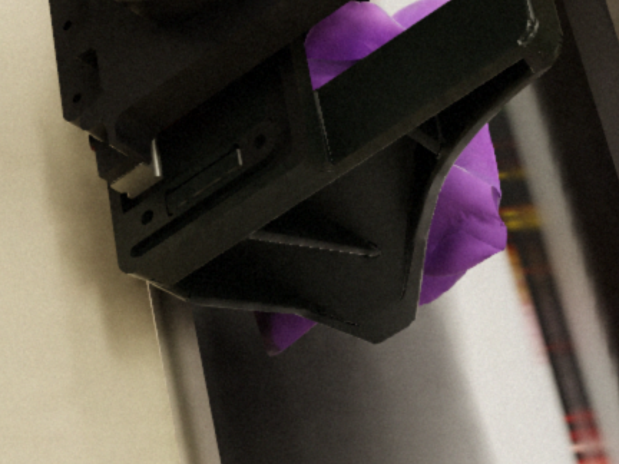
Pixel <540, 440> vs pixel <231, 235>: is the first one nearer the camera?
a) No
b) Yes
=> a)
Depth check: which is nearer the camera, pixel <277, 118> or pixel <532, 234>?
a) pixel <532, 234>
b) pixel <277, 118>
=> b)
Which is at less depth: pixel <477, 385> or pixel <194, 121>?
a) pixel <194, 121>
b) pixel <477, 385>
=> a)
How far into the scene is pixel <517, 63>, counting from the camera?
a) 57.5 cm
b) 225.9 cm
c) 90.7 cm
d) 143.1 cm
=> a)
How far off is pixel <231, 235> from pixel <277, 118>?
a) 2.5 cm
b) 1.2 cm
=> a)
